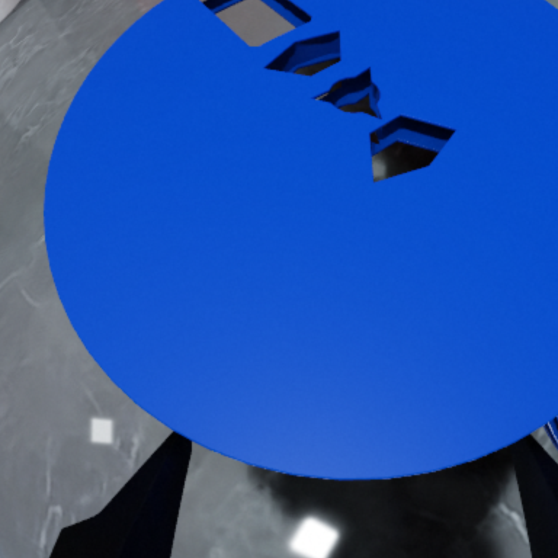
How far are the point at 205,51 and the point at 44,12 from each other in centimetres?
33.4

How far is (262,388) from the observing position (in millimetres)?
79

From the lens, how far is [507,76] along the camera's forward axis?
9.3cm

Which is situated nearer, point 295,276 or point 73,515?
point 295,276

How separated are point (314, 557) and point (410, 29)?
0.636 ft

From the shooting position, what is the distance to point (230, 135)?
99 mm

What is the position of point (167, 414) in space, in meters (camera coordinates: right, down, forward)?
(-0.023, 0.027, 0.081)

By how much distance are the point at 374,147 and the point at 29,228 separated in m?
0.208

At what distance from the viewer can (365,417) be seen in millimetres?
74

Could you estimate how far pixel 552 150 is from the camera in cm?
8.4

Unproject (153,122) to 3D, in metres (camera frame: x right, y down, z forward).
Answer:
(-0.035, -0.042, 0.106)

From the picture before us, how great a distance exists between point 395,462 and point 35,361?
194 millimetres

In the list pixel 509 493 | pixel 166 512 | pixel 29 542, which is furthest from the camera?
pixel 29 542

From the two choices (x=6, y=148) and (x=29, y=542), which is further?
(x=6, y=148)

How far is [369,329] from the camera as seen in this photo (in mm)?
79

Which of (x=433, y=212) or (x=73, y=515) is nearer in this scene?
(x=433, y=212)

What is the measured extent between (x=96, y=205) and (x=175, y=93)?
0.038m

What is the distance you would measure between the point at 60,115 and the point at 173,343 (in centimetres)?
23.7

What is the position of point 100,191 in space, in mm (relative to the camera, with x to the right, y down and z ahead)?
(-47, -22, 101)

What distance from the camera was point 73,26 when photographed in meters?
0.279

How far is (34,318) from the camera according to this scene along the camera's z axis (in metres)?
0.201

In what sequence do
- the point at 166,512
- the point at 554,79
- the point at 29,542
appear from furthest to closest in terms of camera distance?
1. the point at 29,542
2. the point at 554,79
3. the point at 166,512

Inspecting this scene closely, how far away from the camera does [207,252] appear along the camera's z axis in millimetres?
90
